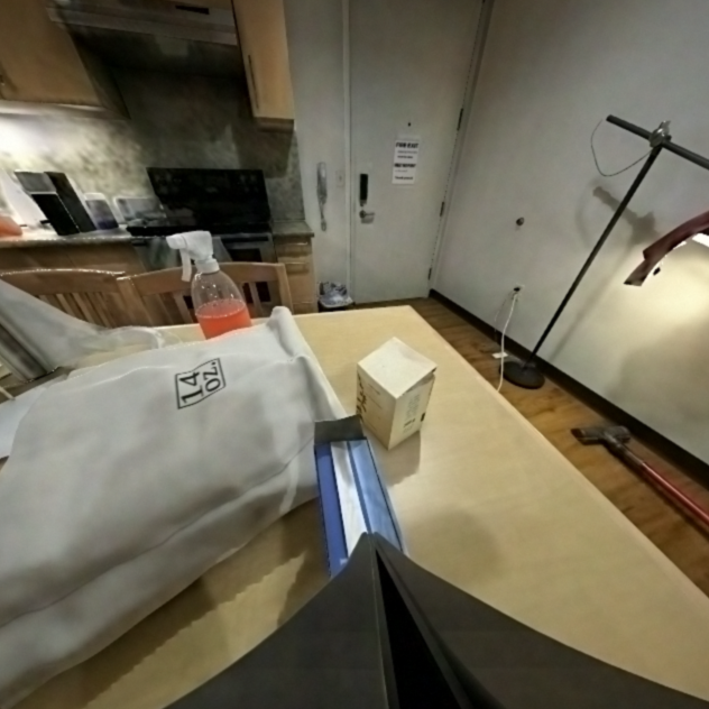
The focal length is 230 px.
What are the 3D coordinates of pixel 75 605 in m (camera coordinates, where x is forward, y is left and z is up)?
(0.160, 0.201, -0.180)

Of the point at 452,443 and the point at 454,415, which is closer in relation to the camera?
the point at 452,443

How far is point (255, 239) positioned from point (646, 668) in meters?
1.72

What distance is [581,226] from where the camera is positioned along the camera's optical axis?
4.272ft

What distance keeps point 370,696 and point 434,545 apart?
29.8 centimetres

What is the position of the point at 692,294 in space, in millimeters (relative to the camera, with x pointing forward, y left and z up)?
(977, -1438, 256)

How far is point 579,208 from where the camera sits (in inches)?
51.18

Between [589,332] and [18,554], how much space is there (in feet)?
6.62

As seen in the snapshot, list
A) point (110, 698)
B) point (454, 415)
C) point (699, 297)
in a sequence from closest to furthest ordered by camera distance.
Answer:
point (110, 698), point (454, 415), point (699, 297)

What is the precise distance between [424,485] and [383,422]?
9.2 centimetres

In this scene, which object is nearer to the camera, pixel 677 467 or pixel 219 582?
pixel 219 582

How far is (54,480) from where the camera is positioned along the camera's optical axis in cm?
18.9

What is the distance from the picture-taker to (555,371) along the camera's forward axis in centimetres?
154.1

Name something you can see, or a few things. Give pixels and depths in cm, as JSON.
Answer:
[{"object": "cream box", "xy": [393, 366], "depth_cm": 29.4}, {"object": "spray bottle", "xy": [224, 304], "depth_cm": 38.0}]

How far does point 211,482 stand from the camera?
0.19 meters

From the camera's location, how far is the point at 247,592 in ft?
0.68

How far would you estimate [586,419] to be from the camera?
1.32m

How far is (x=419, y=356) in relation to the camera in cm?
29.7
